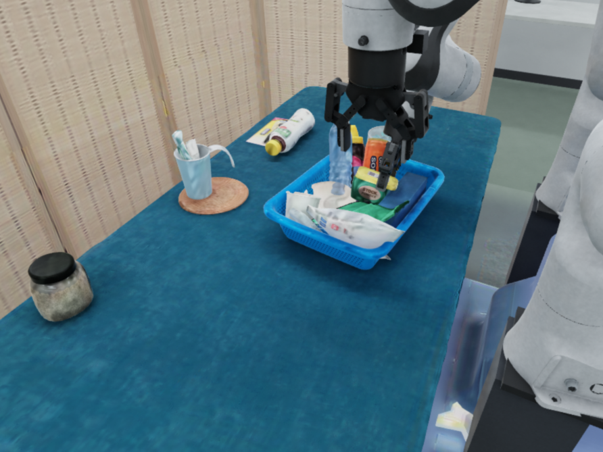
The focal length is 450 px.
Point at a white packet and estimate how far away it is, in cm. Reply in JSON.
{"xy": [372, 231], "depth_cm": 79.4}
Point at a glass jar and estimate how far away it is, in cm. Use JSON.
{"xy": [63, 307], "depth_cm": 74.3}
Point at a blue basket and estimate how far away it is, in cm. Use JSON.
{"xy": [330, 246], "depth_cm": 86.9}
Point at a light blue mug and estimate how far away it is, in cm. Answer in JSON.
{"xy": [202, 179], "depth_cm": 101.9}
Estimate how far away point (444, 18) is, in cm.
42.0
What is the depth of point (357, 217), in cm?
79.4
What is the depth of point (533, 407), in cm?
69.4
